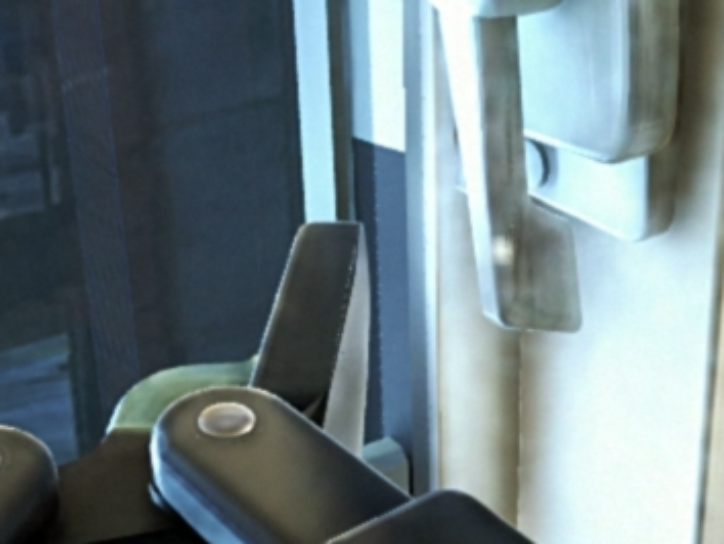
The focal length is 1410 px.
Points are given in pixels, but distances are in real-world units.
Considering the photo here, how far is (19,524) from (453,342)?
75 mm

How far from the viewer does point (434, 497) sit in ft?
0.31

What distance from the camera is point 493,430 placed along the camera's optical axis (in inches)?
6.96

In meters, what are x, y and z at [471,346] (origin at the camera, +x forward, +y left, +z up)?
(0.169, -0.013, -0.009)

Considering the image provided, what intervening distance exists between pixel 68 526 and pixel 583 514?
78 mm

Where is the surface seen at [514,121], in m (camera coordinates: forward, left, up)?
(0.135, -0.015, 0.015)

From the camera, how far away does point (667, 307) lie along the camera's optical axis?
0.14m

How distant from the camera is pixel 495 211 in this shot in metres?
0.14

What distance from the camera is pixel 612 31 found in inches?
5.06

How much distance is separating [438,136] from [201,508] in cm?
6.3

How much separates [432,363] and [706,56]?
0.179 ft

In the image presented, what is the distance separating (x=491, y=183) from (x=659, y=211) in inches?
0.70

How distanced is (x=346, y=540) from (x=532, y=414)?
0.276 feet

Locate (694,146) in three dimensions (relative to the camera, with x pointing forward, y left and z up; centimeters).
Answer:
(13.6, -3.2, 1.2)

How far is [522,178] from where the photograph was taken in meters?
0.14

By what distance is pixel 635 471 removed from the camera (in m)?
0.16

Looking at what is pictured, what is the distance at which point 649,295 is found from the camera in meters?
0.15

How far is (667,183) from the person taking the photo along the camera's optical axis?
5.45 inches
